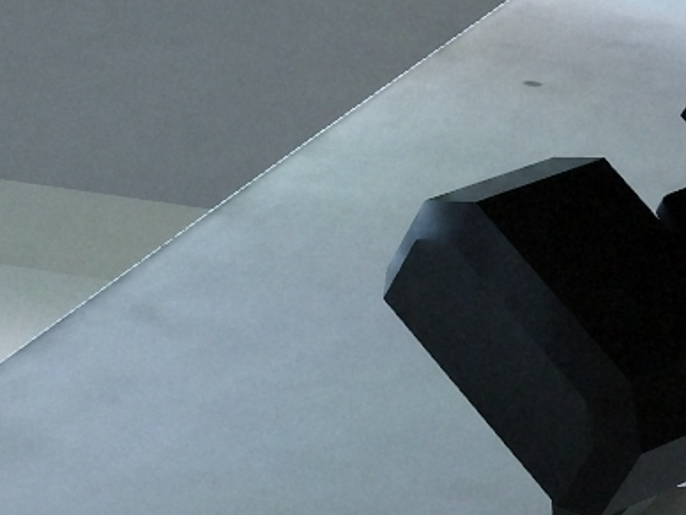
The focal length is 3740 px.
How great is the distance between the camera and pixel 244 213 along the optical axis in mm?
1078

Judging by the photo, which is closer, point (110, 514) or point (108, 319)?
point (110, 514)

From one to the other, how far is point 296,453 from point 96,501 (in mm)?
55

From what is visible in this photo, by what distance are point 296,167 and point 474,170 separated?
53 millimetres

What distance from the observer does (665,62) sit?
1217mm

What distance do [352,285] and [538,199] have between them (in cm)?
36.7

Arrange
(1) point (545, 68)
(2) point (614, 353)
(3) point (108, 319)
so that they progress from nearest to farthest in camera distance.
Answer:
(2) point (614, 353)
(3) point (108, 319)
(1) point (545, 68)

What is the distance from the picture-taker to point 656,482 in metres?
0.653

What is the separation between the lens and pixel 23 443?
3.013ft

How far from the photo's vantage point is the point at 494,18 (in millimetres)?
1264

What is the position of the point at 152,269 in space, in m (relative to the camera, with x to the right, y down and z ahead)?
(-0.053, 0.003, 1.033)

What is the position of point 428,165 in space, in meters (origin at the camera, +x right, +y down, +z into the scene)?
(0.026, -0.028, 1.119)

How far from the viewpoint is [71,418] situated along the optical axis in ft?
3.062

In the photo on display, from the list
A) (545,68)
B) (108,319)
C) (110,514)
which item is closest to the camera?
(110,514)

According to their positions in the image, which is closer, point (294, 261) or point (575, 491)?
point (575, 491)

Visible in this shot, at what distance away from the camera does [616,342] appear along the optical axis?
0.639 m

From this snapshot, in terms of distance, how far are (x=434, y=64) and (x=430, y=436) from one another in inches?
12.18

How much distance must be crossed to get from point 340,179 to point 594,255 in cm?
45.6

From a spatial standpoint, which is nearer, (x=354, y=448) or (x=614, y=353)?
(x=614, y=353)

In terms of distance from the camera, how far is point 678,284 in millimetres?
656

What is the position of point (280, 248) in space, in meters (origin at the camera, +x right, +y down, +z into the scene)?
(-0.018, -0.002, 1.050)

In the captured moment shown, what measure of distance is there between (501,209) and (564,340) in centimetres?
2.8

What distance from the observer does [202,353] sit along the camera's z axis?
0.975 meters
